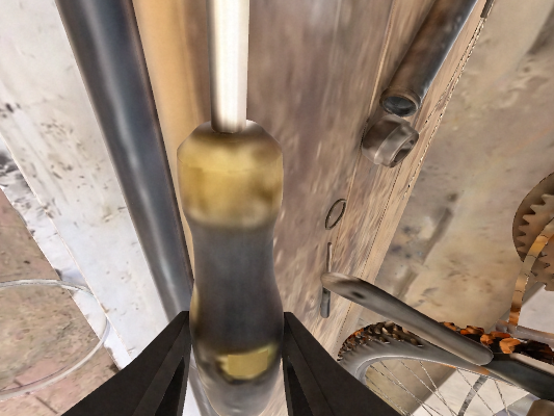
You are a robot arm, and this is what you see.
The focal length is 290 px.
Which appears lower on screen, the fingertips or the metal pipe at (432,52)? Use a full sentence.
The fingertips are lower in the 2D image.
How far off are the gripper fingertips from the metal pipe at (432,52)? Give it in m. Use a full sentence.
From the end effector fingertips to the metal pipe it is 0.199 metres.
